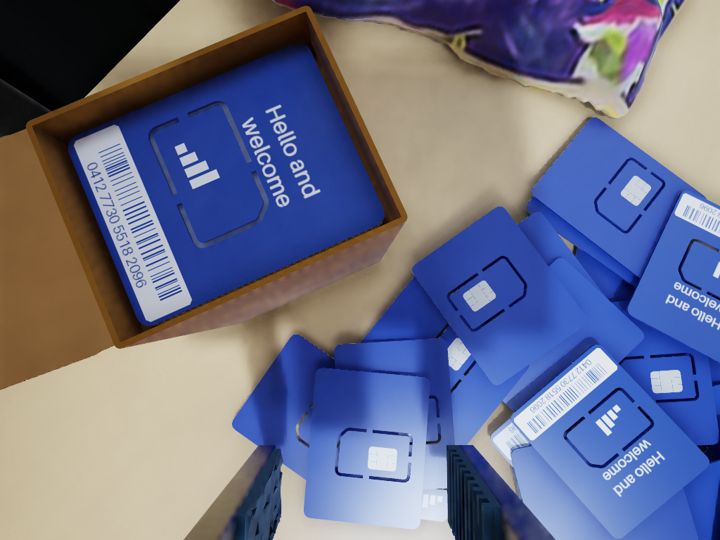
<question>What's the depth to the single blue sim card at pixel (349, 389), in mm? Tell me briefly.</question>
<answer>Its depth is about 153 mm.</answer>
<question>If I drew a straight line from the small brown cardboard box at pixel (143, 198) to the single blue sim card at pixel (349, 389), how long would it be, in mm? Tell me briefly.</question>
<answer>The distance is about 100 mm.</answer>
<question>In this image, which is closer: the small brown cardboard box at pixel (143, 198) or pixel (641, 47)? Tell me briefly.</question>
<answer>The small brown cardboard box at pixel (143, 198) is in front.</answer>
